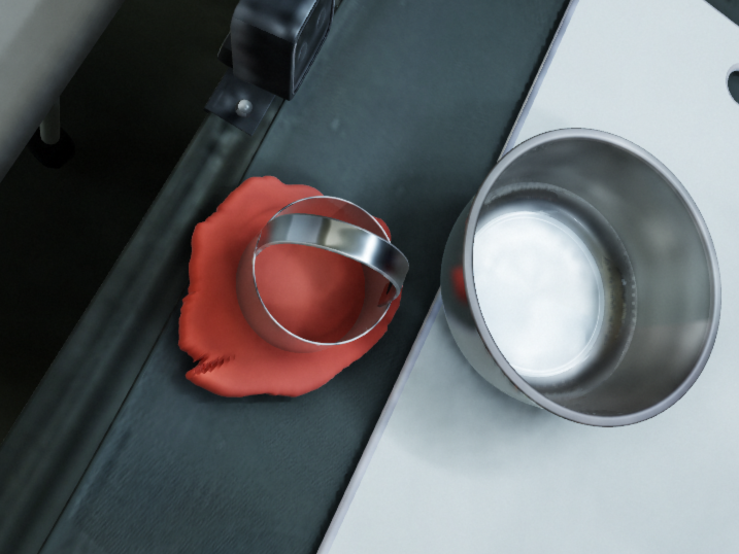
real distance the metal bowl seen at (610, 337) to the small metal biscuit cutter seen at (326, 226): 178 millimeters
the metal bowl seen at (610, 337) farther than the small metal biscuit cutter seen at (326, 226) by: 118 millimeters
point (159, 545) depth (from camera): 312 millimeters
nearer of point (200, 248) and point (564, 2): point (200, 248)
